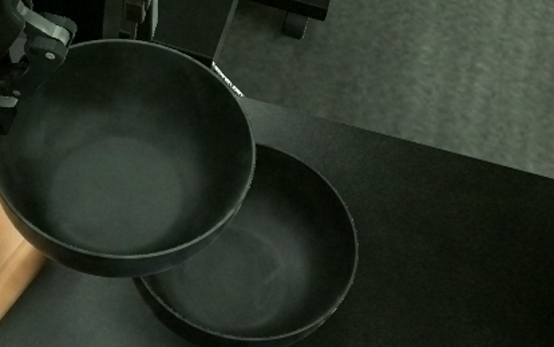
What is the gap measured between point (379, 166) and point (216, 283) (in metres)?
0.19

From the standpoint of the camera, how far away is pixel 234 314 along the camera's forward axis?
837 mm

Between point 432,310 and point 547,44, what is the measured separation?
1.34 m

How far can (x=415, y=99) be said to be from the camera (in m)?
1.98

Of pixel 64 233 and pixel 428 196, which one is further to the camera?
pixel 428 196

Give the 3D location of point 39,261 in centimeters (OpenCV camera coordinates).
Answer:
(-17.5, 6.6, 81.3)

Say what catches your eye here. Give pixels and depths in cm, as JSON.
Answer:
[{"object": "black bowl", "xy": [177, 140], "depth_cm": 76.7}]

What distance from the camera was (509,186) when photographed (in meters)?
0.96

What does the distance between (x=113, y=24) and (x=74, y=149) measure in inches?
23.28

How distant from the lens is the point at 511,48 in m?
2.09

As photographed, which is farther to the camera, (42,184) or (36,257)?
(36,257)

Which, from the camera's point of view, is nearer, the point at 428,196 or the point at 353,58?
the point at 428,196

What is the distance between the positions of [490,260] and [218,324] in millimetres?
235

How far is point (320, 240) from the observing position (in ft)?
2.82

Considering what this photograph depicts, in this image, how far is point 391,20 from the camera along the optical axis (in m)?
2.08

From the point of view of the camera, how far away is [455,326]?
87.4 cm

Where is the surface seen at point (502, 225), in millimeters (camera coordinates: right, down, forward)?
(185, 43, 937)

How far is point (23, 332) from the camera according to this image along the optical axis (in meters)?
0.80
